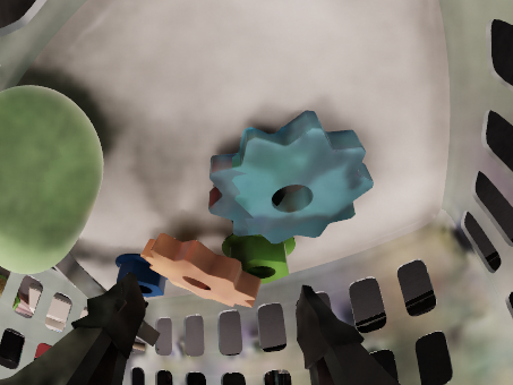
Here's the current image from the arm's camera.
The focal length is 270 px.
To grasp the spot at pixel (167, 108), the jaws have to slide left.
Measured left/right from the fingertips, the spot at pixel (413, 239) sits 93 millimetres right.
The left/right gap between the gripper fingers and the spot at pixel (42, 275) measures 119 millimetres left.
In the eye-in-hand camera, the up/down gap between the gripper's aim and the spot at pixel (42, 275) is 39 millimetres down.
Ignoring sideways offset, the spot at pixel (42, 275) is ahead of the fingertips along the gripper's axis by 29 millimetres.
The forward offset of the spot at pixel (167, 108) from the gripper's fingertips along the tool axis is 6 millimetres.
The forward offset of the spot at pixel (413, 239) from the gripper's fingertips along the tool axis is 19 millimetres.
